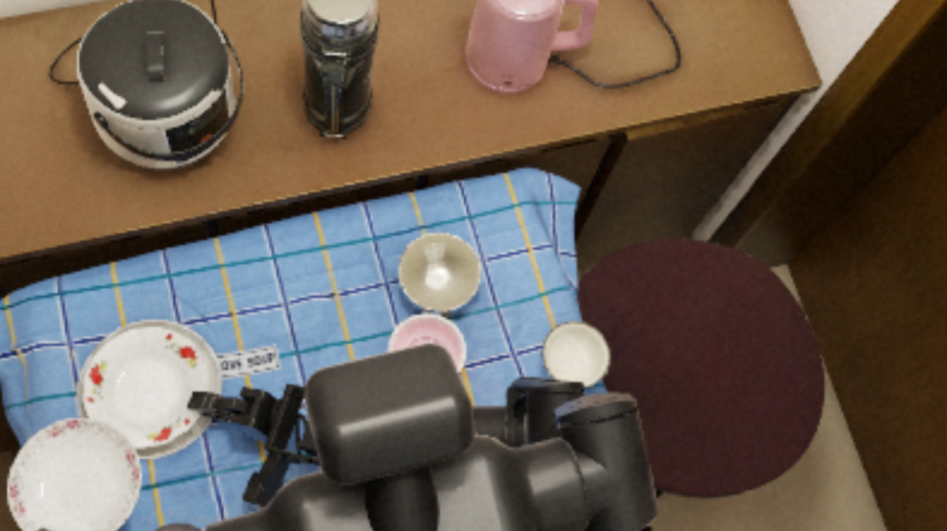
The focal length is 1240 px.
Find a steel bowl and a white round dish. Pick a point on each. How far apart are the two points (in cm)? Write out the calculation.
Steel bowl: pixel (445, 289), depth ≈ 197.6 cm
White round dish: pixel (92, 503), depth ≈ 170.9 cm
Offset across the image ≈ 54.7 cm
Depth offset = 197.6 - 170.9 = 26.7 cm
Total distance = √(offset across the image² + depth offset²) = √(54.7² + 26.7²) = 60.9 cm
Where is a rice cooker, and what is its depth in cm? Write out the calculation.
Pixel: (181, 92)
Edges: (122, 4), (199, 158)
Size in the image = √((199 - 122)² + (158 - 4)²) = 172 px
Physical size ≈ 25.9 cm
Distance from the camera = focal length × physical size / size in the image = 1240 × 25.9 / 172 = 186.7 cm
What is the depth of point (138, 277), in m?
1.926
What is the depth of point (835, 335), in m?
2.751
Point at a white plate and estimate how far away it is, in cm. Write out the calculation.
Pixel: (147, 395)
Edges: (98, 351), (198, 417)
Size in the image = √((198 - 98)² + (417 - 351)²) = 120 px
Physical size ≈ 18.0 cm
Distance from the camera = focal length × physical size / size in the image = 1240 × 18.0 / 120 = 186.0 cm
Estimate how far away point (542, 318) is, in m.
1.986
